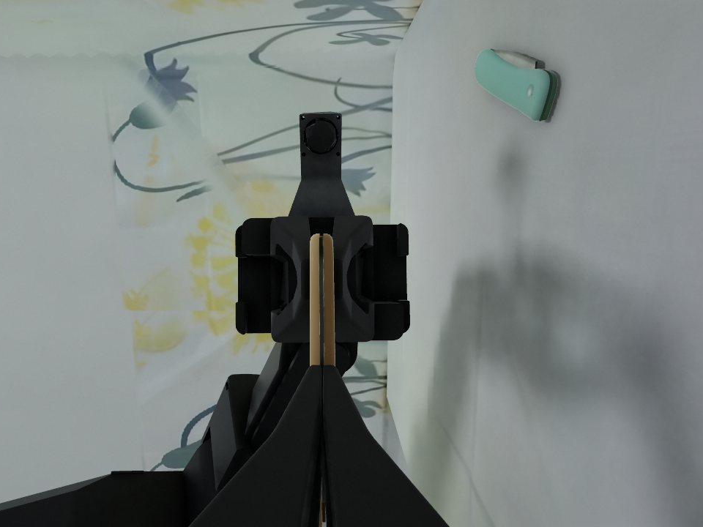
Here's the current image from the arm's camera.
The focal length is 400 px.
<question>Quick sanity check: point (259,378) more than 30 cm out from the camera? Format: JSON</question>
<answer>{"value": true}</answer>
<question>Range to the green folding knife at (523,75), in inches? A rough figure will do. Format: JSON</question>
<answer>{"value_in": 9}</answer>
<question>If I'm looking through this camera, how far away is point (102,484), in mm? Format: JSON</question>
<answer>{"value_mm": 423}</answer>
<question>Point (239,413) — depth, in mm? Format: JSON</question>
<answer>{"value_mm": 400}</answer>
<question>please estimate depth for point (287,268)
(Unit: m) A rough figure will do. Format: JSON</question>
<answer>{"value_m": 0.20}</answer>
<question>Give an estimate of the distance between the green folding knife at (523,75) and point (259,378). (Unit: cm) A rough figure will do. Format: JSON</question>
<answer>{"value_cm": 35}</answer>
